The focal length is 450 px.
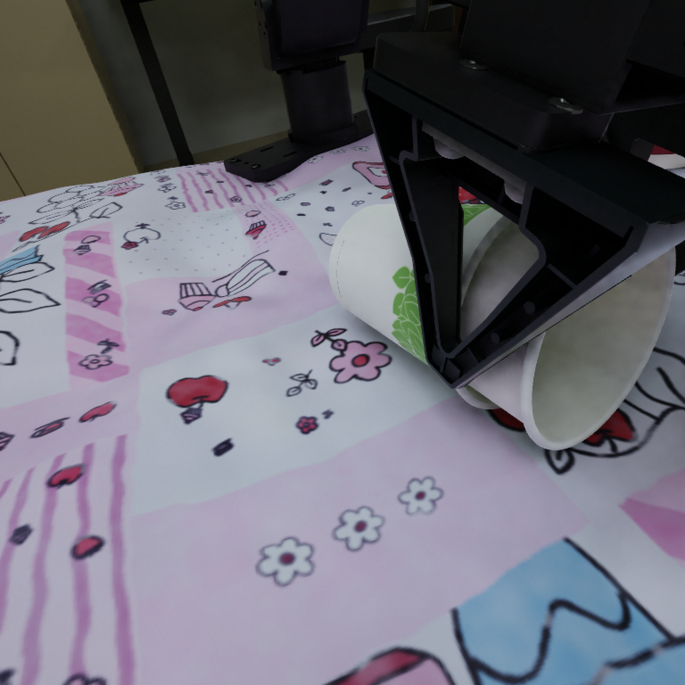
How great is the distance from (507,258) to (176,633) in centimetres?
13.2

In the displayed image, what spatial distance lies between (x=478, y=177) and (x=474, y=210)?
50 millimetres

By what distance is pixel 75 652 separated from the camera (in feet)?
0.359

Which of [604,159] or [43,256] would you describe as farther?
[43,256]

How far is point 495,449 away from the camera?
0.497 ft

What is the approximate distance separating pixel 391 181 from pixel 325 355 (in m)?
0.111

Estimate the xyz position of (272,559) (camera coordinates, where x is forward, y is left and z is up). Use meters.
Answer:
(0.129, 0.020, -0.062)

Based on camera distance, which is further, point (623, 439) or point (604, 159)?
point (623, 439)

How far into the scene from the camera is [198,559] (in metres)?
0.129

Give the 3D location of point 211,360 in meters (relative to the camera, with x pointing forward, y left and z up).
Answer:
(0.213, 0.061, -0.009)

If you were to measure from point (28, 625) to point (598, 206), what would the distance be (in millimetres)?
153

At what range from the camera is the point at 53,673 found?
10.6 centimetres

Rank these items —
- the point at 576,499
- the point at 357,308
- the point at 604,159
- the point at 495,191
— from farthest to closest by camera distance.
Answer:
the point at 357,308 → the point at 576,499 → the point at 495,191 → the point at 604,159

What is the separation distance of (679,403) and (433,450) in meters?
0.090

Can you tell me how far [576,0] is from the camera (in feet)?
0.211

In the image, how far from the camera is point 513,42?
0.243ft

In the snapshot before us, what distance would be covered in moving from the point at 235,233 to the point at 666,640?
0.303m

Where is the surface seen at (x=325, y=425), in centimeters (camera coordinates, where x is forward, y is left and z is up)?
(17.6, 0.7, -3.2)

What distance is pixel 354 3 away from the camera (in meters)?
0.351

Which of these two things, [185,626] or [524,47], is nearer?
[524,47]

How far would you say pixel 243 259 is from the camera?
0.303m

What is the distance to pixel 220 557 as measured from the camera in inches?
5.12

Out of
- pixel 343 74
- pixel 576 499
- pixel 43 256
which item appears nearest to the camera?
pixel 576 499
